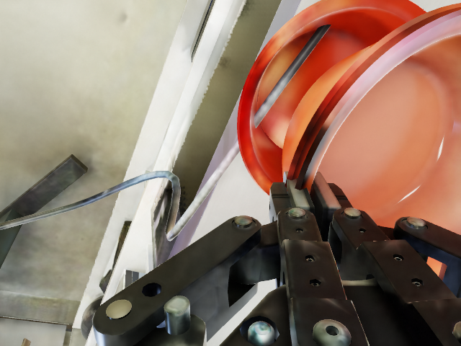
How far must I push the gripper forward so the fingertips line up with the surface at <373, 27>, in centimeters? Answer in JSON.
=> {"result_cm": 12.9}
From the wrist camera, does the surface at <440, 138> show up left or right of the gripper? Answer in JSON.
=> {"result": "right"}
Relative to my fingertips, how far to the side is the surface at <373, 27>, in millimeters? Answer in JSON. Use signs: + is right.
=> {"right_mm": 71}
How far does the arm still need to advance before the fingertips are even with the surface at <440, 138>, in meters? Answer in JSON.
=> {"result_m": 0.066}
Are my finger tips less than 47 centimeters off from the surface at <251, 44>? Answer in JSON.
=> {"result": true}
